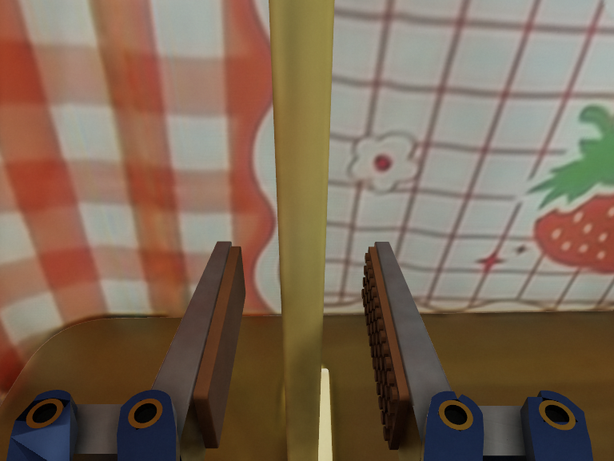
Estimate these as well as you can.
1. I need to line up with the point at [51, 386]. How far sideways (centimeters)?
To be in line with the point at [51, 386], the fingertips should slide 19 cm left.
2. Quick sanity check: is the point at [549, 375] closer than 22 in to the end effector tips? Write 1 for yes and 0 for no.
1
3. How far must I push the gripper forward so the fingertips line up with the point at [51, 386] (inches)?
The forward distance from the fingertips along the gripper's pointing direction to the point at [51, 386] is 4 in.
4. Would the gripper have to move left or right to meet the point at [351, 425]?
The lateral correction needed for the point at [351, 425] is to the right.
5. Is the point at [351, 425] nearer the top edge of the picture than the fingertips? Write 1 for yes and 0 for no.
0.
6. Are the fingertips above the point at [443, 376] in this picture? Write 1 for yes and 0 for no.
1.
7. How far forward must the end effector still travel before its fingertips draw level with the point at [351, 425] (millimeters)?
The approach-axis offset between the TCP and the point at [351, 425] is 66 mm.
